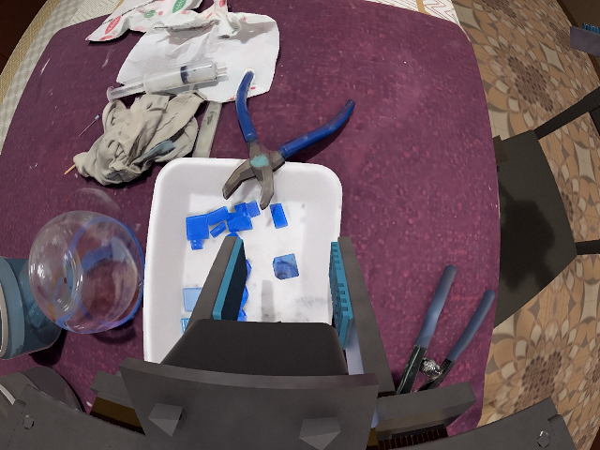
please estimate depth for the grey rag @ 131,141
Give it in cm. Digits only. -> 20.5
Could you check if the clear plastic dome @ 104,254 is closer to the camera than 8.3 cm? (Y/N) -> N
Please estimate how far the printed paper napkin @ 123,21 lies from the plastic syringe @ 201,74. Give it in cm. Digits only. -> 20.2
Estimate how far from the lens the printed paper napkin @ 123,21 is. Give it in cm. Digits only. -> 24.7
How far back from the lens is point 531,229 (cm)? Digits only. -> 55.9
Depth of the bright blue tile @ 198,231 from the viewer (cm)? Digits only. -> 22.2
